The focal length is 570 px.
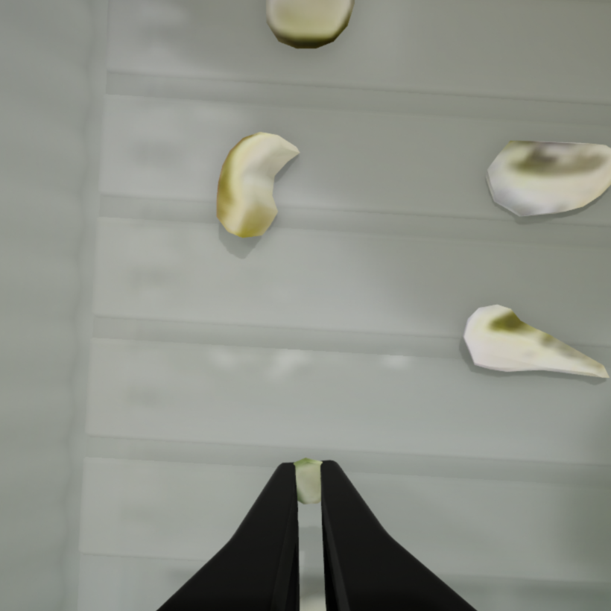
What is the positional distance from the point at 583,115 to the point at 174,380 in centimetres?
12.0

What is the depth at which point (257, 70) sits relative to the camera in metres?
0.138

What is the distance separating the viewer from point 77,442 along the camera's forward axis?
141mm

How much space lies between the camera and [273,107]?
0.455 ft

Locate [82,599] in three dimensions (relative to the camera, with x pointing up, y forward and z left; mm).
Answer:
(-74, 143, 56)

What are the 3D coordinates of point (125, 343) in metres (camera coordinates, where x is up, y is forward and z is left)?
(-0.009, 0.140, 0.044)

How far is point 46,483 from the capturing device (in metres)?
0.135

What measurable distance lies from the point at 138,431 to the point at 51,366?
26mm

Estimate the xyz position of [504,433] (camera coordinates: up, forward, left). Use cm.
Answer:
(-3.2, 14.1, -5.0)

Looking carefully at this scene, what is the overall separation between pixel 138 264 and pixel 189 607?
9.3 centimetres

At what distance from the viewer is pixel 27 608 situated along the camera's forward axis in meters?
0.132

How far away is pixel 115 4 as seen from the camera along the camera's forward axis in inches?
5.40

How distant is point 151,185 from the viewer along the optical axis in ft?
0.455

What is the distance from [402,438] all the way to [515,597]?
0.164ft

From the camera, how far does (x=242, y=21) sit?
138 millimetres

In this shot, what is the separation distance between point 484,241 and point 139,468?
0.335 ft

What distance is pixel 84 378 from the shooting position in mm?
140

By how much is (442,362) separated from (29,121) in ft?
0.361
